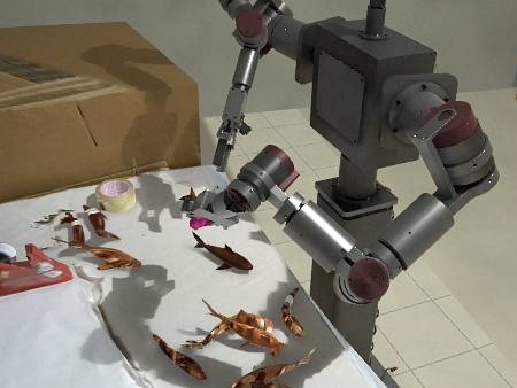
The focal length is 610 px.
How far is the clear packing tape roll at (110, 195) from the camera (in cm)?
159.5
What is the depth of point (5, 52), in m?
1.92
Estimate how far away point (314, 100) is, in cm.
159.2
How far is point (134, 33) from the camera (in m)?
2.12
